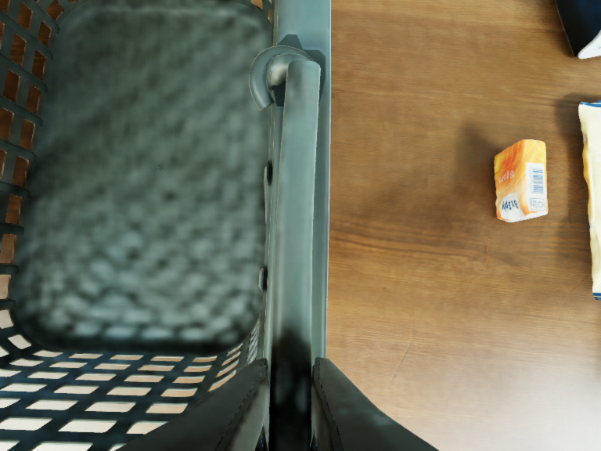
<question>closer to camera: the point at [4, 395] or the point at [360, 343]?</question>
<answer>point at [4, 395]</answer>
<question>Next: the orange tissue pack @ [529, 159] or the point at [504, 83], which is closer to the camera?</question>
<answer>orange tissue pack @ [529, 159]</answer>
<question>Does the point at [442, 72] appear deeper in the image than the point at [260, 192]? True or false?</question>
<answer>true</answer>
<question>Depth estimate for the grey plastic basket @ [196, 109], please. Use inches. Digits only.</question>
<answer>14.2</answer>
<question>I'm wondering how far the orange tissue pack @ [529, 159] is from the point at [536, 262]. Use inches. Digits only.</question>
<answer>4.5</answer>
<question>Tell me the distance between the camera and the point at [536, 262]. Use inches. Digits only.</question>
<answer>14.5</answer>
